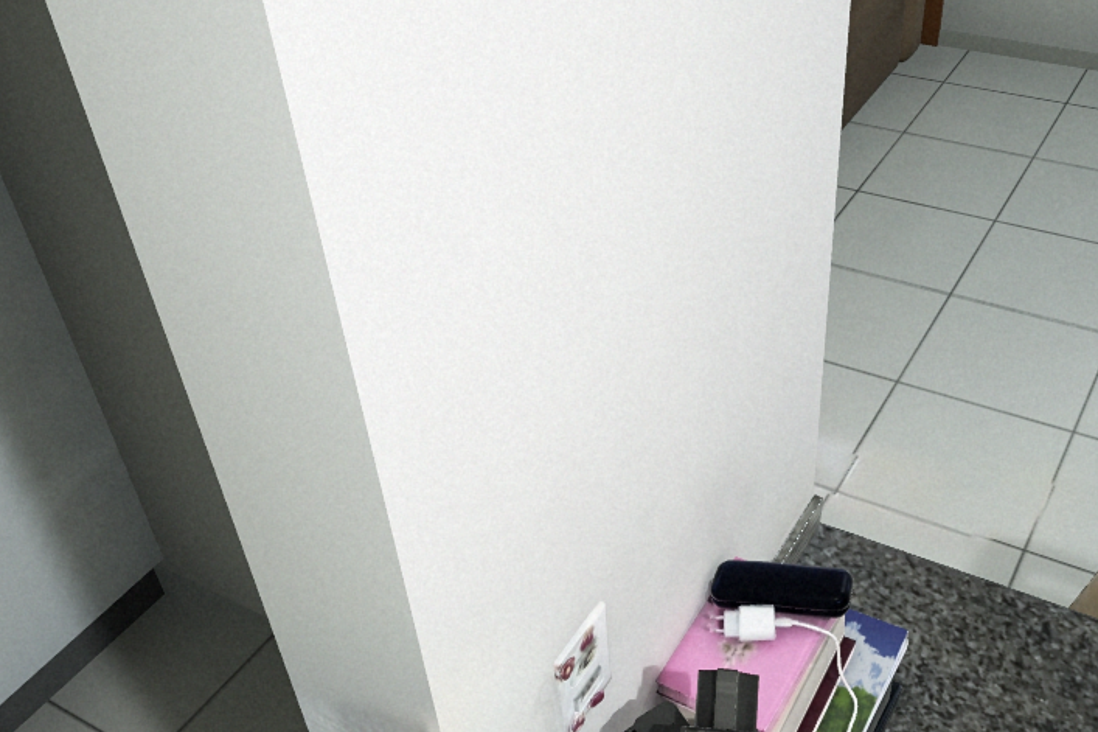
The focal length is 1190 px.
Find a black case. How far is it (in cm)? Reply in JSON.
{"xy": [800, 588], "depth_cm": 136.8}
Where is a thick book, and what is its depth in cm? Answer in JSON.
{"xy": [802, 700], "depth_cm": 134.3}
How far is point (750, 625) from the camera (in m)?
1.352
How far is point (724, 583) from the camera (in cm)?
138.6
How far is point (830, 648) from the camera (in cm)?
139.9
